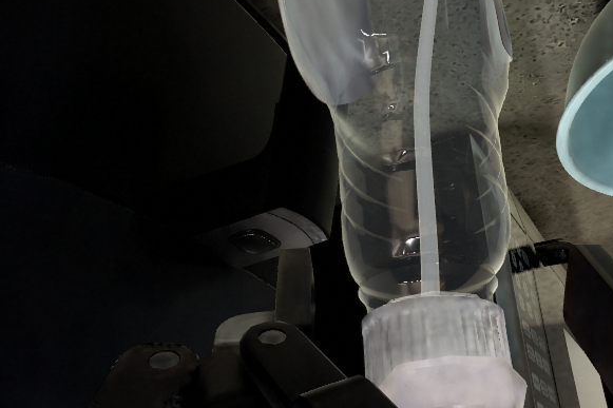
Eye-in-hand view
### Could you tell me how far to the left or right the spot at [223, 226] is from the fingers? Answer in cm. Leave out the unit. Use signs: + is right.
-6.4

### How far ahead of your fingertips is the spot at [223, 226], counting only the way the gripper faces? Answer in cm. Leave out the unit.
7.9

### Robot, how far forward along the gripper's pointing direction is the spot at [102, 328] from your fingertips? Answer in cm. Leave out the unit.
3.6

### What move in the plane normal to the approach direction makes the tool tip face the spot at [102, 328] head-on? Answer in cm. Leave out the unit. Positive means right and down.
(-9.8, +3.6)

### What is the current distance between the fingertips and the spot at [508, 132]? Answer in cm. Leave out the unit.
32.9

